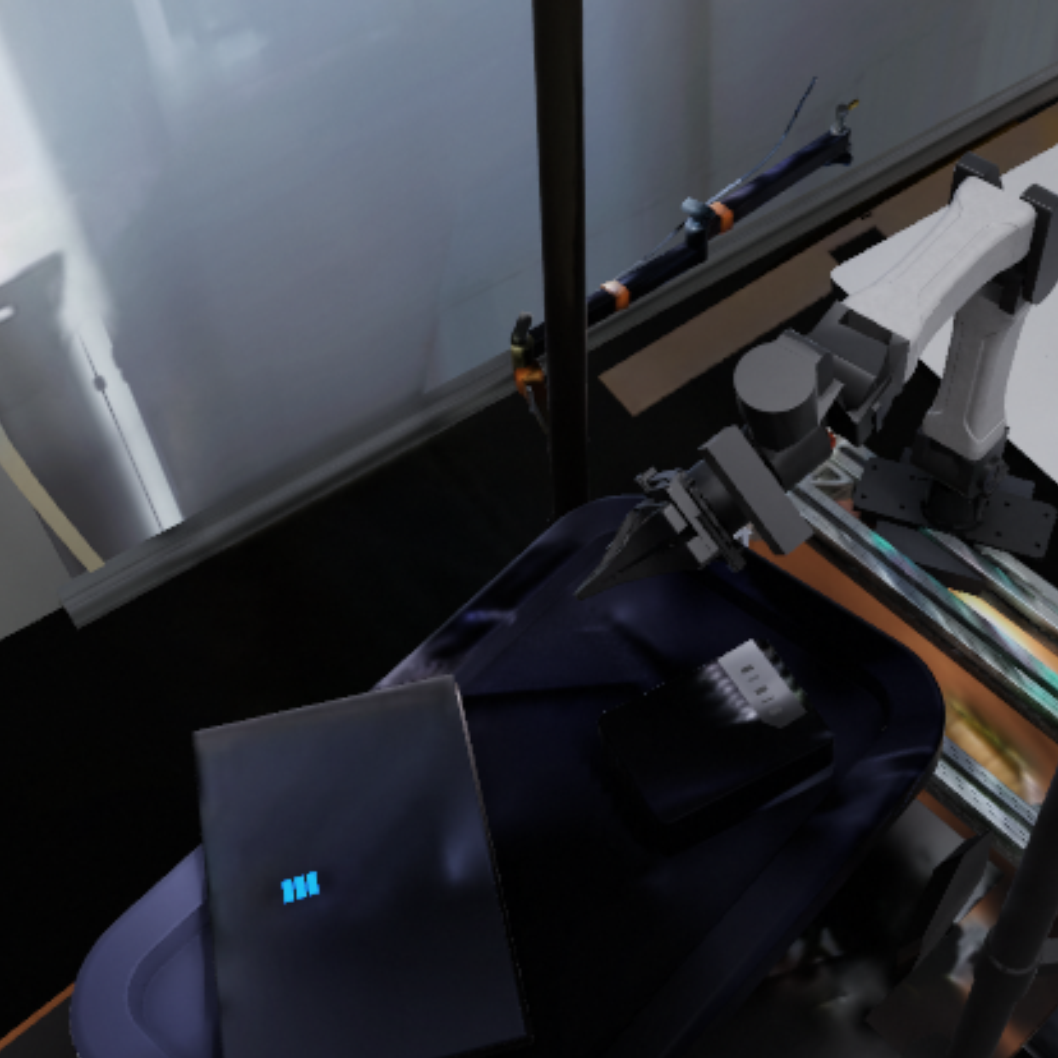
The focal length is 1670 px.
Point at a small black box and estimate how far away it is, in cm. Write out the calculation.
Location: (691, 739)
Opposite edges: (623, 792), (810, 698)
Apparent size = √((810 − 623)² + (792 − 698)²) = 209 px
Real size ≈ 16.3 cm
Distance = focal length × real size / apparent size = 1670 × 16.3 / 209 = 130.2 cm
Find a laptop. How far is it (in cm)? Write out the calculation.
Location: (379, 934)
Opposite edges: (209, 926), (495, 864)
Apparent size = √((495 − 209)² + (926 − 864)²) = 293 px
Real size ≈ 21.3 cm
Distance = focal length × real size / apparent size = 1670 × 21.3 / 293 = 121.4 cm
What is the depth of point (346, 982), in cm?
120.9
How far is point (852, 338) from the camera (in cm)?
123.2
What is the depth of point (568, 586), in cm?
146.5
